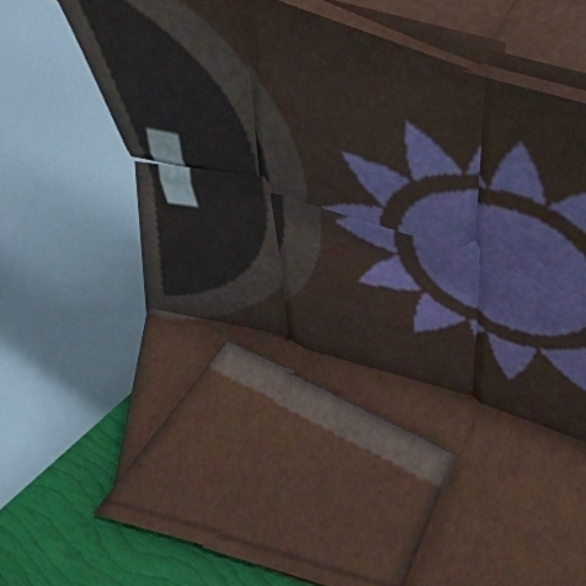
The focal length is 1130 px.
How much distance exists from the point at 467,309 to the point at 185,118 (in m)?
0.117

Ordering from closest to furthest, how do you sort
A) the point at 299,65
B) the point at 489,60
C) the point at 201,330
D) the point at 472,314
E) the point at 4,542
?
the point at 489,60 → the point at 299,65 → the point at 472,314 → the point at 4,542 → the point at 201,330

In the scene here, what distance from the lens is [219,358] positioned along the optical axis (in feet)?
1.473

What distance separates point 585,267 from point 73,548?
21.5 cm

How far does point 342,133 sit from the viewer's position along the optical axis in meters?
0.353

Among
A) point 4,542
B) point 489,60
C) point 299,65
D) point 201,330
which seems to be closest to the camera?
point 489,60

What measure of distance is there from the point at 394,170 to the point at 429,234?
0.028 metres

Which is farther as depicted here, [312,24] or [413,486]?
[413,486]

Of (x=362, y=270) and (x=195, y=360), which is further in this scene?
(x=195, y=360)

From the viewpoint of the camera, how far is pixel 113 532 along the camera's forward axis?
42.9cm

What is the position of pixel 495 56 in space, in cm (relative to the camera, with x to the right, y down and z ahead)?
(5.6, -6.5, 30.7)

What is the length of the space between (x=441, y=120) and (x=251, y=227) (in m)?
0.098

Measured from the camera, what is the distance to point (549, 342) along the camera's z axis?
384mm

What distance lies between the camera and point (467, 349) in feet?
1.345

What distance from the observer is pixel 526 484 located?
41.2cm

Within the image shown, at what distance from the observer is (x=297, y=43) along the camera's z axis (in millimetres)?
333

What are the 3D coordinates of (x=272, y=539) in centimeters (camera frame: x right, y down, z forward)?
(-0.7, 8.9, 41.3)

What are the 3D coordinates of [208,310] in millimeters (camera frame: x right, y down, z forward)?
(-34, 7, 457)

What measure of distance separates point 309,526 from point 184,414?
67 mm

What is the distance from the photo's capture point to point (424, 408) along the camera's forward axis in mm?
432

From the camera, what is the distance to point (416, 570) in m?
0.405

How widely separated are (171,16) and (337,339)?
149 mm
